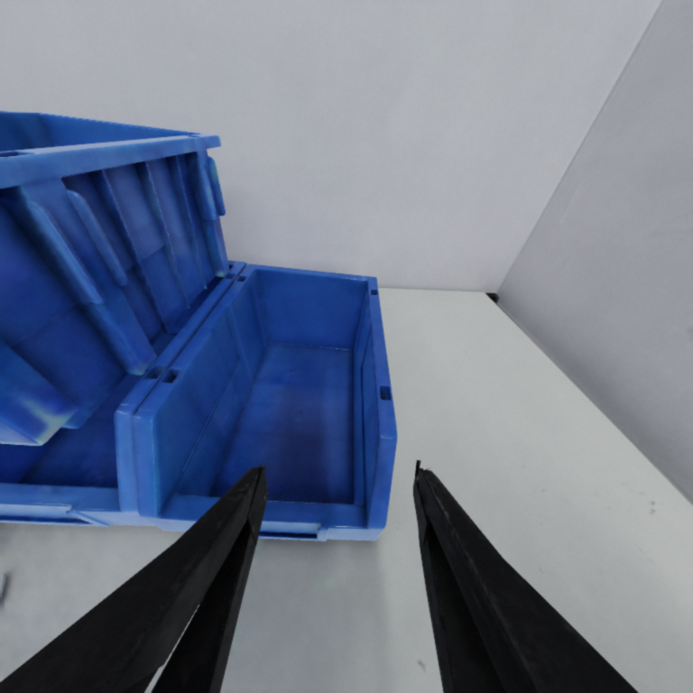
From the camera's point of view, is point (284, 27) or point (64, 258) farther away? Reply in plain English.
Point (284, 27) sits farther back.
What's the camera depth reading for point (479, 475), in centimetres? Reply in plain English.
The depth is 24.8 centimeters.
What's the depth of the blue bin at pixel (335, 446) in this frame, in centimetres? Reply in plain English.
25.2 centimeters or so.
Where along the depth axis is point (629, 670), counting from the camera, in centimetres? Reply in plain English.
16.2 centimeters.
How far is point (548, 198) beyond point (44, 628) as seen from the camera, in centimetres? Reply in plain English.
Looks like 29.0 centimeters.
